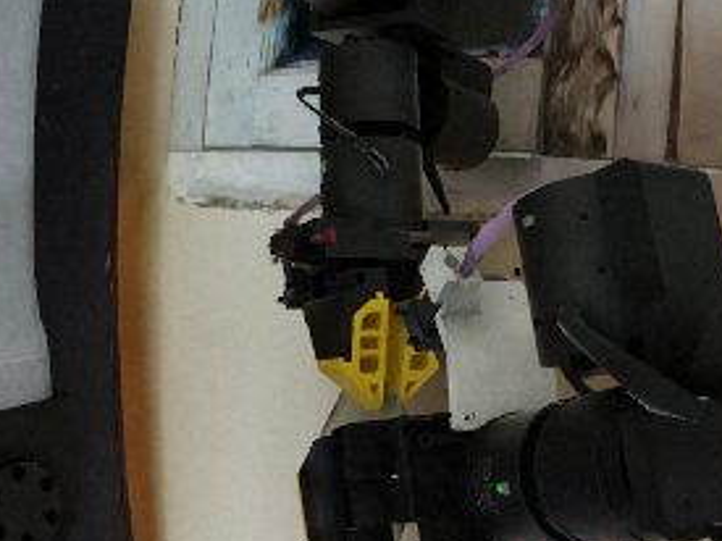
From this vantage point, how far off is pixel column 439, row 523?
Options: 2.884 meters | 0.671 meters | 1.391 meters | 0.324 meters
Answer: 0.324 meters
Measure how much further back pixel column 156, row 368 is relative to pixel column 592, row 481.
Options: 0.297 meters | 0.149 meters | 0.590 meters
Answer: 0.590 meters
I'd like to know which is nearer the camera: pixel column 400, row 334 or pixel column 3, row 229.
Options: pixel column 400, row 334 | pixel column 3, row 229
Answer: pixel column 3, row 229
Distance of pixel column 676, row 537 from the lens?
Options: 0.146 meters | 0.240 meters
Answer: 0.240 meters
